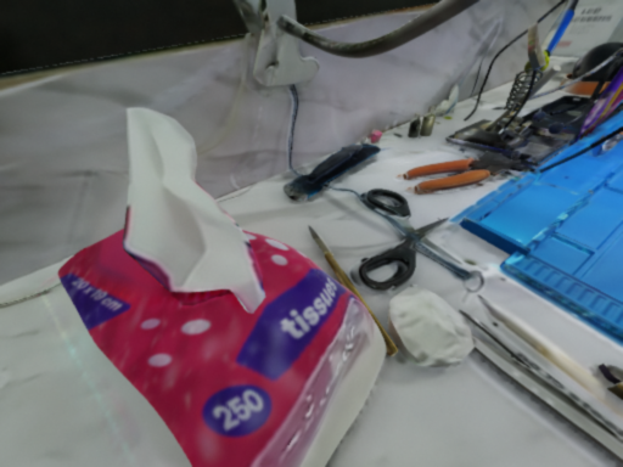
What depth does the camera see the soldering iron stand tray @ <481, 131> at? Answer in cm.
33.0 centimetres

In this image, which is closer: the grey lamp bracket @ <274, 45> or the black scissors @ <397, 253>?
the black scissors

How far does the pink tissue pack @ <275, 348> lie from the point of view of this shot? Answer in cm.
8.4 centimetres

